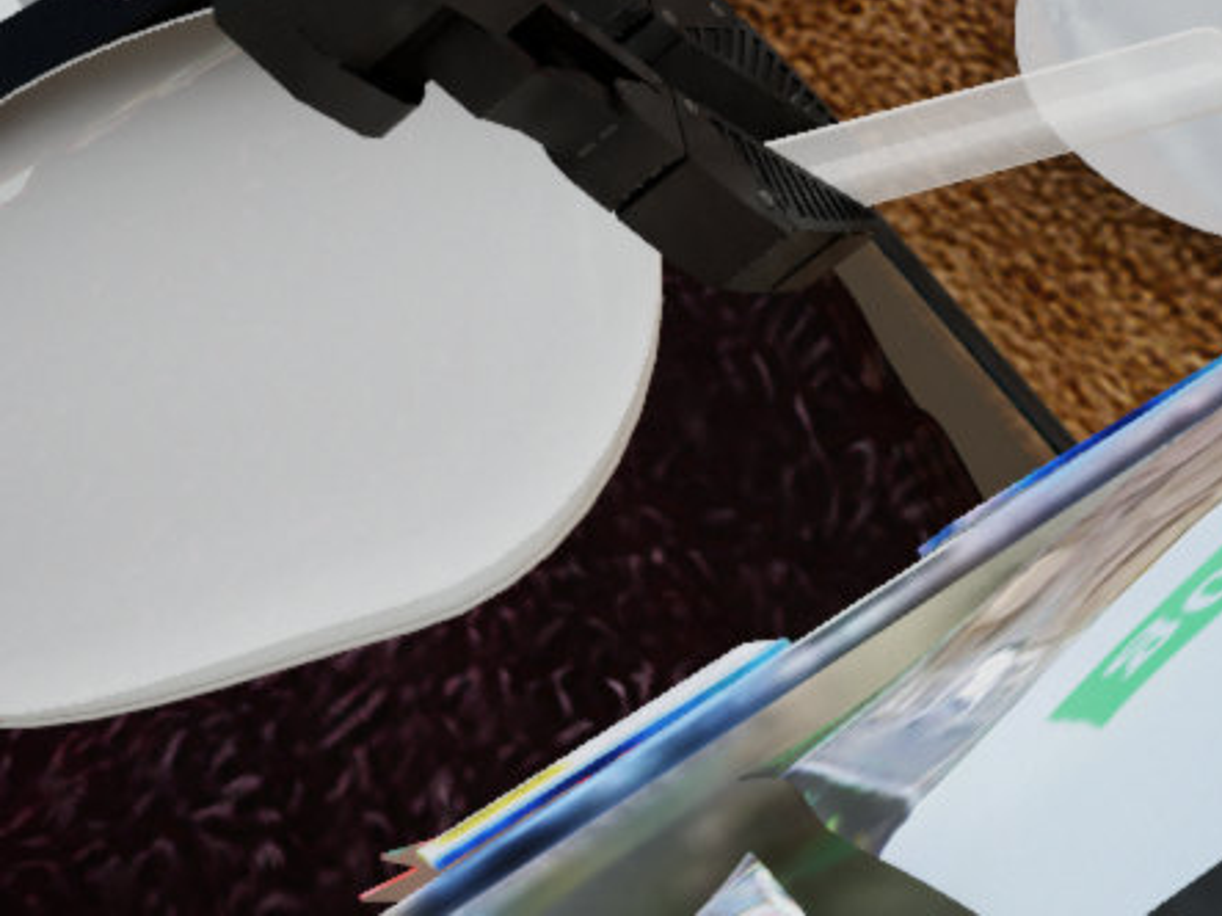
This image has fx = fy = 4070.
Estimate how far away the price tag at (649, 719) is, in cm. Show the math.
True size ≈ 6.7 cm
Edges: (425, 862), (774, 640)
Size in the image = √((774 − 425)² + (862 − 640)²) = 414 px
Depth = focal length × true size ÷ size in the image = 4070 × 6.7 ÷ 414 = 65.9 cm
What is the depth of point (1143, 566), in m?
0.59
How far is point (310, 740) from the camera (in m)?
1.22
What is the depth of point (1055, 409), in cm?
121.4
